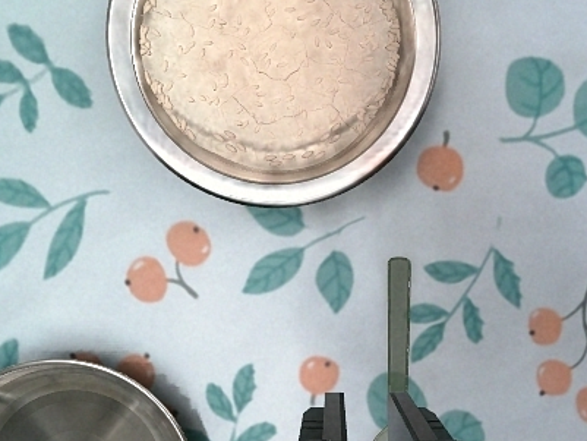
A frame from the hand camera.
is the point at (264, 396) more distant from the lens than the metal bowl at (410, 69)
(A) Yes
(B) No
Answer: A
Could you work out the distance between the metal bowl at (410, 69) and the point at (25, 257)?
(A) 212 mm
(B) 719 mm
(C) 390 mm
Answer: A
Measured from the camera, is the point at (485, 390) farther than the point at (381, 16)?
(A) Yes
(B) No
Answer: A
